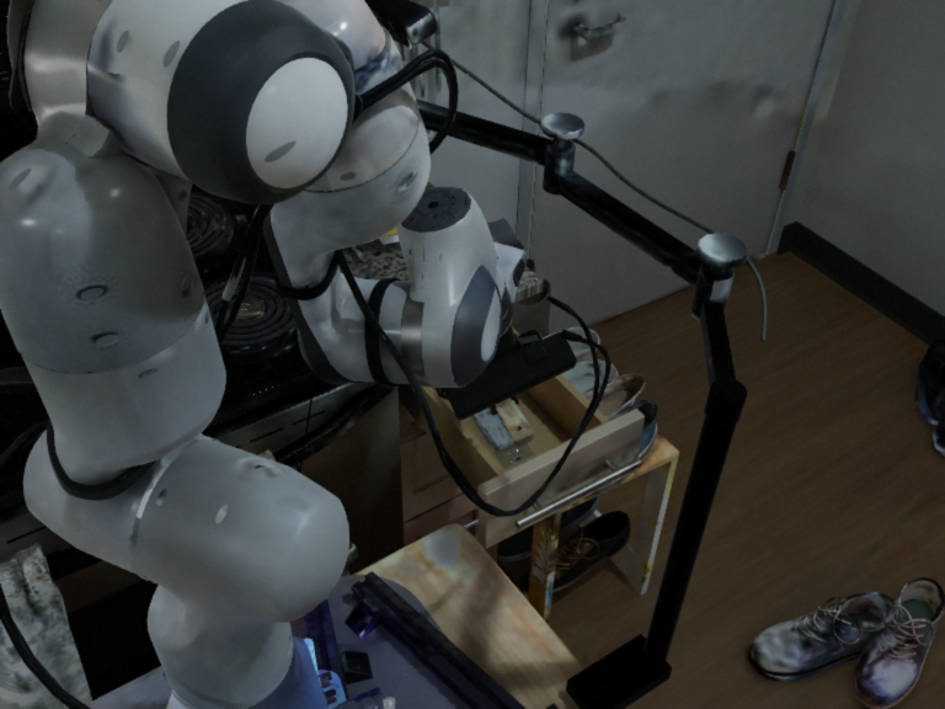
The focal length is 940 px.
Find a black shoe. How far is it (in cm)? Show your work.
Position in the image: (610, 540)
Edges: (575, 531), (598, 564)
Apparent size = √((598 - 575)² + (564 - 531)²) = 40 px
Actual size ≈ 8.5 cm
Depth = focal length · actual size / apparent size = 940 · 8.5 / 40 = 199.8 cm
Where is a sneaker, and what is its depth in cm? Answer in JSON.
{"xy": [898, 652], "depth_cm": 182.8}
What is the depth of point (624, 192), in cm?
240.5
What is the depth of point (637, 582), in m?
1.989
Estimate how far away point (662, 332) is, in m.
2.654
